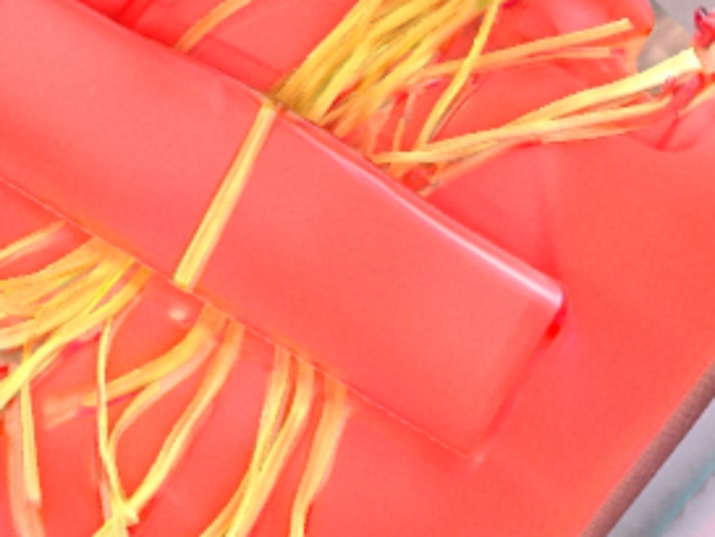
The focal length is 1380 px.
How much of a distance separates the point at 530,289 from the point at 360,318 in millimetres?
92

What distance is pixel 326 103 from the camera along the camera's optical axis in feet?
2.488

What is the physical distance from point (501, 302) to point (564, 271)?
1.67 inches

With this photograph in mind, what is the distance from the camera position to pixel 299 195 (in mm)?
740

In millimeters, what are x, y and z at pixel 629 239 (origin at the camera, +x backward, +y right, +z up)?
(-749, 149, 16)

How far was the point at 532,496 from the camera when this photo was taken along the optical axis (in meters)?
0.734

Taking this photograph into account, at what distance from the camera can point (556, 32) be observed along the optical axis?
30.50 inches

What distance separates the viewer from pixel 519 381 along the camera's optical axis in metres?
0.741

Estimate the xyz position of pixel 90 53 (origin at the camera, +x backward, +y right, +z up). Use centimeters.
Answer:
(-76.3, -14.5, 11.7)

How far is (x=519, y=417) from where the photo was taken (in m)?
0.739

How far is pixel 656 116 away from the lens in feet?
2.528

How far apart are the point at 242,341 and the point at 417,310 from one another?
0.098m

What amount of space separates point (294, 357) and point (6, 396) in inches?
5.93

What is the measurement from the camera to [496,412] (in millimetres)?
724

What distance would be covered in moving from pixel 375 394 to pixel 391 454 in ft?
0.113

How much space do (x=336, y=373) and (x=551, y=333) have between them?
118 mm

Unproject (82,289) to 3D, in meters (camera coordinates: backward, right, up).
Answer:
(-0.748, -0.146, -0.011)

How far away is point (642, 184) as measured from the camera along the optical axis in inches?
29.74
